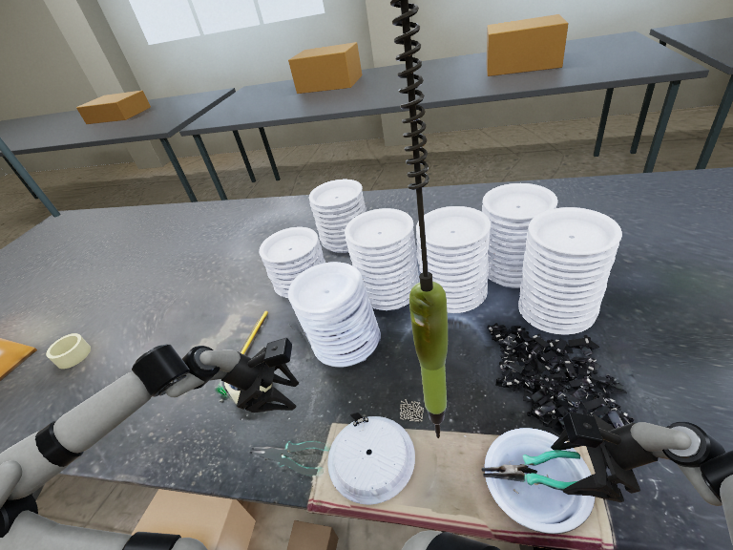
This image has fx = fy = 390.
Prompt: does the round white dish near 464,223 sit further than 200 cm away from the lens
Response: No.

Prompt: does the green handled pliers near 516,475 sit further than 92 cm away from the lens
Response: No.

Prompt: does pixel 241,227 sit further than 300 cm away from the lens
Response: No.

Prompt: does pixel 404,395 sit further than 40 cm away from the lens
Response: Yes.

